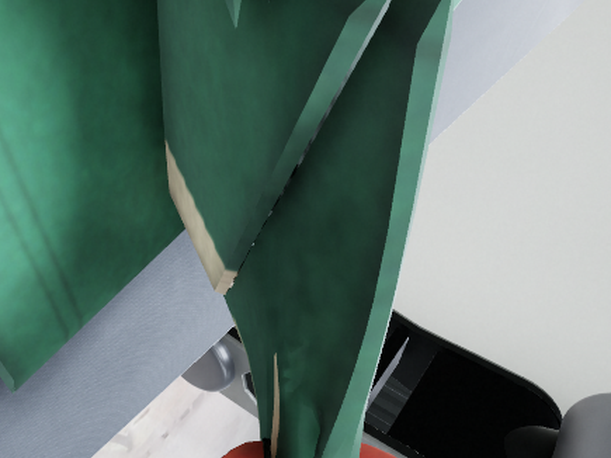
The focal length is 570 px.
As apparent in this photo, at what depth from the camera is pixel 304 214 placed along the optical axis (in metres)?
0.079

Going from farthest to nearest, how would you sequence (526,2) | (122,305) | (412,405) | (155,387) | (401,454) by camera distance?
(412,405) > (401,454) > (526,2) > (155,387) > (122,305)

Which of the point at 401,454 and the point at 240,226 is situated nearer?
the point at 240,226

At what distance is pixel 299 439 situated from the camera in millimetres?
78

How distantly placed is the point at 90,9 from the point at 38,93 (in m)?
0.015

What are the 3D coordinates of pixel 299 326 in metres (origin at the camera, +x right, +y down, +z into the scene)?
(-0.001, 0.014, 0.080)

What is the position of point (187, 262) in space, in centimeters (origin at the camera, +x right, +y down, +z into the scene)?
(-3.5, 1.0, 16.7)

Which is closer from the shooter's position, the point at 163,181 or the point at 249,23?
the point at 249,23

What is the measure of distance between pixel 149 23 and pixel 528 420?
56.4 centimetres

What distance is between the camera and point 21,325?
4.03 inches

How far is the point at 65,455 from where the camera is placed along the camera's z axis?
0.505 ft

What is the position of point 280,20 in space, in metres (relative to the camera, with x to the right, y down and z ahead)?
(-0.003, -0.022, 0.062)

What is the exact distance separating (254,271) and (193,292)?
8.6cm

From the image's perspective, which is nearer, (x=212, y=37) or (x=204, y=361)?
(x=212, y=37)

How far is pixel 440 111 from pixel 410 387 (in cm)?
41.0

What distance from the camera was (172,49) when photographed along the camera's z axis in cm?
9.7

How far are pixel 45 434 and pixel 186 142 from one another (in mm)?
90

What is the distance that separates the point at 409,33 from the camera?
54 millimetres

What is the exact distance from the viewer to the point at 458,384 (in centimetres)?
58.8

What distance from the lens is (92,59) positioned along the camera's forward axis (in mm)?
92

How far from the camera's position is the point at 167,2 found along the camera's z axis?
0.304 ft

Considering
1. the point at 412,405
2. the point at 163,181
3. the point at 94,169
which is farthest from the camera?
the point at 412,405

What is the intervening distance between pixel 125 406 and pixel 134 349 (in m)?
0.024
